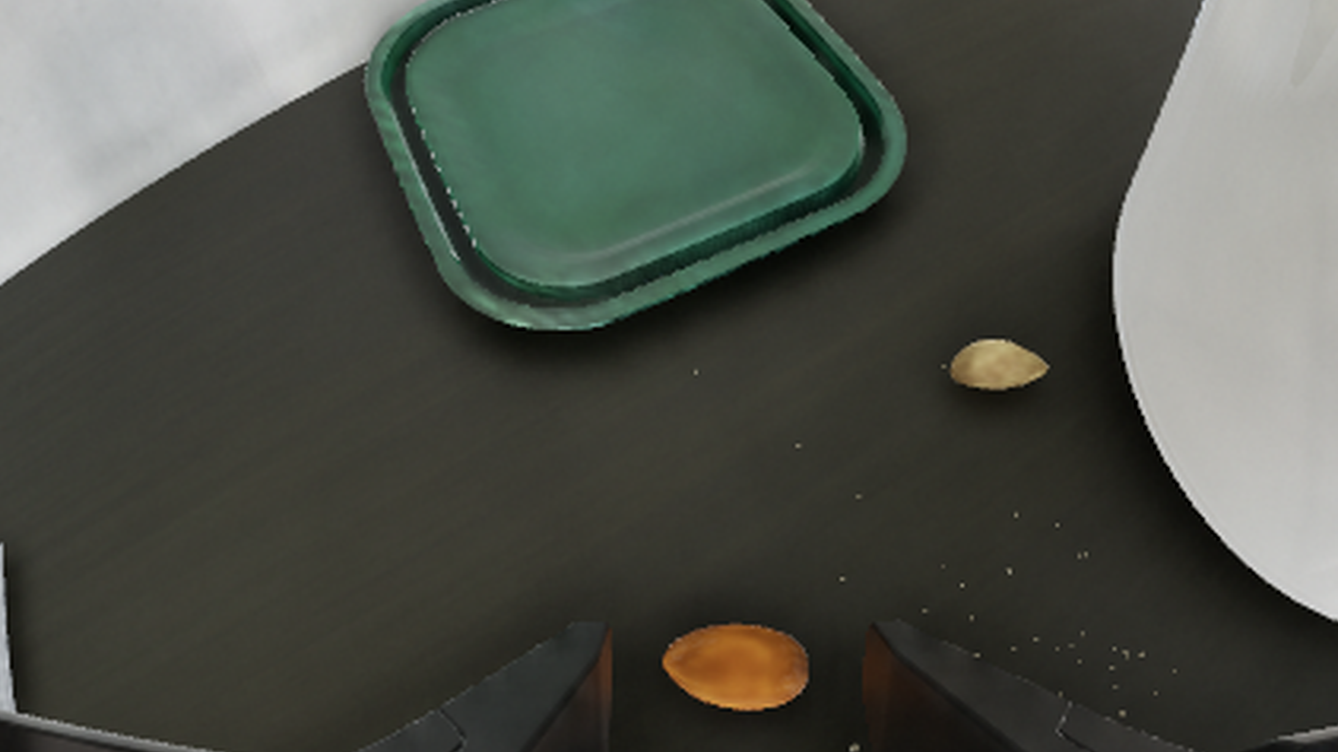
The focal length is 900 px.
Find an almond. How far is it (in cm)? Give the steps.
Pixel: (759, 664)
Edges: (665, 667), (808, 667)
Size in pixels = 808 - 665 = 143 px
True size ≈ 2.0 cm
Distance from the camera = focal length · true size / size in pixels = 900 · 2.0 / 143 = 12.6 cm
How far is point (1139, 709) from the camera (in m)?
0.117
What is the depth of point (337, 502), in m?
0.134
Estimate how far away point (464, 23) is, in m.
0.176
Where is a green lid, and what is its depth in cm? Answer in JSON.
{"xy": [626, 188], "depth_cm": 15.7}
